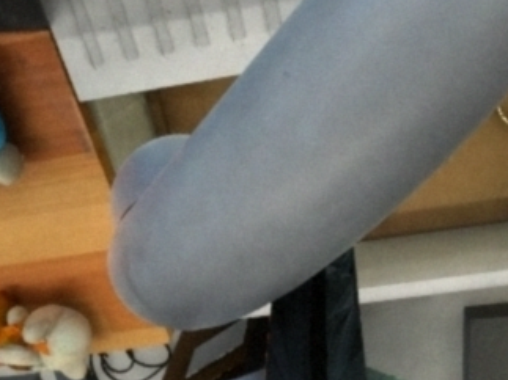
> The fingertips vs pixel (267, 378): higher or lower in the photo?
higher
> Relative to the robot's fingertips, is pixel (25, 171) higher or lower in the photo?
higher
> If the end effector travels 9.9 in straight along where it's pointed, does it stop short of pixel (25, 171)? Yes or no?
no
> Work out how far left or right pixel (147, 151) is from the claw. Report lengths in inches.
left: 1.6 in
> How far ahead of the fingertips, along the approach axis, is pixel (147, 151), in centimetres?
3.9 cm
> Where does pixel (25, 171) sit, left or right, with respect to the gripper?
left
